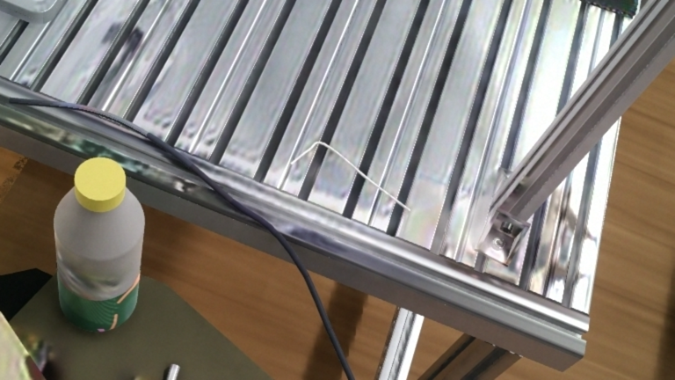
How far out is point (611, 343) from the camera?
1621mm

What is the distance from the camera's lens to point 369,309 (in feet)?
5.060

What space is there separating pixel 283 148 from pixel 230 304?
30.15 inches

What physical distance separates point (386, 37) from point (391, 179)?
15.8 centimetres

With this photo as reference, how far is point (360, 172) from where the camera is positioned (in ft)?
2.535

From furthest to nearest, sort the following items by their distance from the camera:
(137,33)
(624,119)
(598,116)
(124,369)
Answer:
(624,119) > (137,33) > (124,369) > (598,116)

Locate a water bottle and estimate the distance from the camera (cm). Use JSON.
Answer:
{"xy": [105, 212], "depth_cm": 58.8}

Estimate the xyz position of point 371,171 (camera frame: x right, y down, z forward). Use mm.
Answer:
(29, -16, 777)

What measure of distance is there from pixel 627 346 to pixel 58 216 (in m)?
1.271

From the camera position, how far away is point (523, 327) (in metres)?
0.736

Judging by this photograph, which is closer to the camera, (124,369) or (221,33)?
(124,369)

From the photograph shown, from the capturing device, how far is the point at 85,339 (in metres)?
0.737

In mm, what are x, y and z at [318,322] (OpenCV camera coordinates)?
(-32, 223, 1508)

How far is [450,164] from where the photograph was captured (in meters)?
0.800

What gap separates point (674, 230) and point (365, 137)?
1.189 m

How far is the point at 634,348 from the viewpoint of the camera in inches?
64.06

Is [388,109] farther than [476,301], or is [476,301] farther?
[388,109]

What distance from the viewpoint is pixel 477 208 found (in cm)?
78.4
